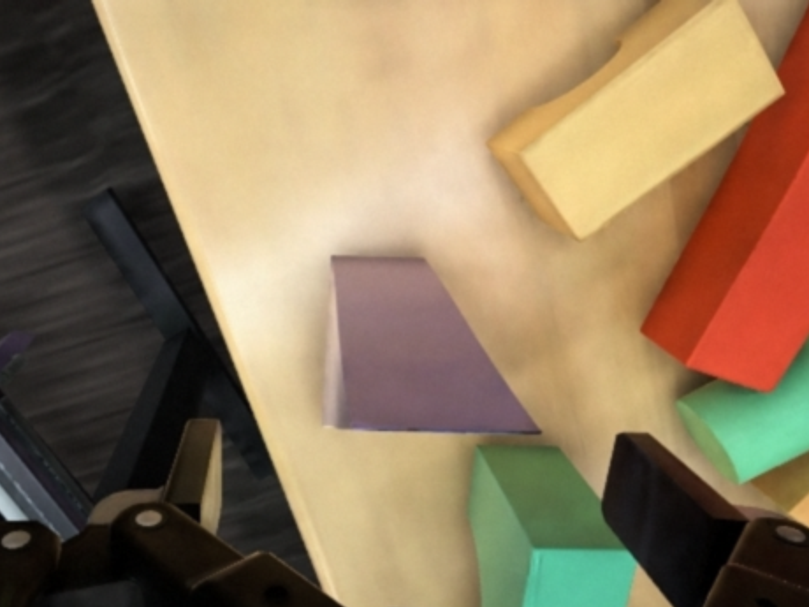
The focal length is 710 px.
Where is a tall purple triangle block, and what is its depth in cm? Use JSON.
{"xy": [393, 354], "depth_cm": 17.7}
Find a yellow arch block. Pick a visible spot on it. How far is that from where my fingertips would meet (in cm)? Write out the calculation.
Where the fingertips would meet: at (406, 436), depth ≈ 17.0 cm
Yellow arch block: at (630, 138), depth ≈ 22.9 cm
Ahead = object depth − fingertip depth = 22.9 − 17.0 = 5.9 cm
Right of the fingertips ≈ 8.1 cm
Down from the fingertips ≈ -8.9 cm
Total distance = √(ahead² + right² + down²) = √(5.9² + 8.1² + (-8.9)²) = 13.4 cm
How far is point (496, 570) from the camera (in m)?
0.278
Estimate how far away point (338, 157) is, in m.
0.267
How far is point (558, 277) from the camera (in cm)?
28.4
